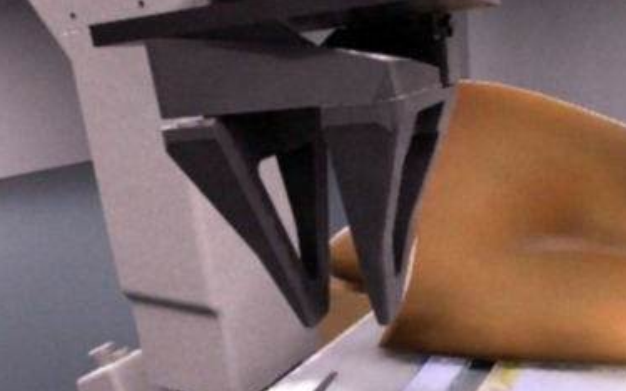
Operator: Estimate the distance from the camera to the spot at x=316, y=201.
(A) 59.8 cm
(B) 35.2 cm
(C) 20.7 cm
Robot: (C)
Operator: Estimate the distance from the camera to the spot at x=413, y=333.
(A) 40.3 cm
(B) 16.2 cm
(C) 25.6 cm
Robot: (A)
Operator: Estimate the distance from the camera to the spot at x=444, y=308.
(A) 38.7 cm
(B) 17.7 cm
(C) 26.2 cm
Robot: (A)
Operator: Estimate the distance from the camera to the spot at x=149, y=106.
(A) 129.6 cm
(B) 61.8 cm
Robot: (B)
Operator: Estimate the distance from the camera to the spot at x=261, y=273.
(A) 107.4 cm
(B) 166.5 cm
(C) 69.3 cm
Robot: (C)
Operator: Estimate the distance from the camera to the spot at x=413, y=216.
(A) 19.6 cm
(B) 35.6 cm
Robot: (A)
